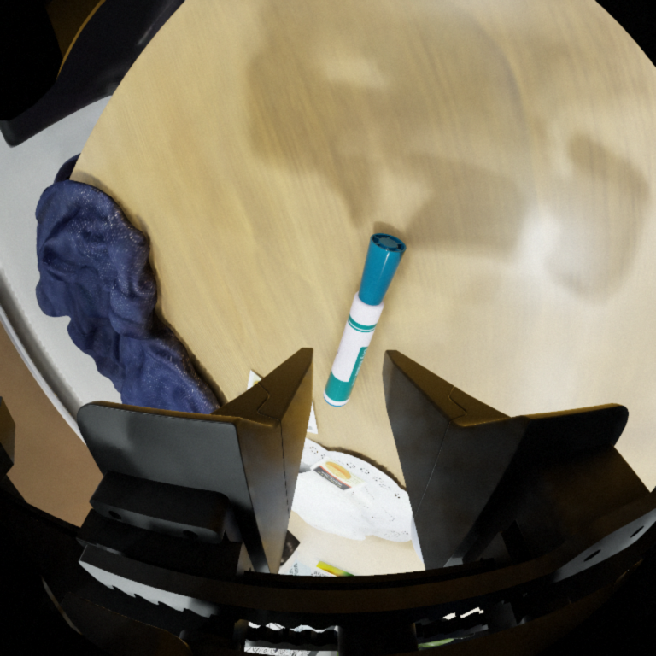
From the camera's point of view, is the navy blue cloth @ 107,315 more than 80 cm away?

No

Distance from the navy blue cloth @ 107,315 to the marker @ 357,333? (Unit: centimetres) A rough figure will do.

37 cm

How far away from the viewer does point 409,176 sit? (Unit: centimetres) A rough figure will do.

13 cm

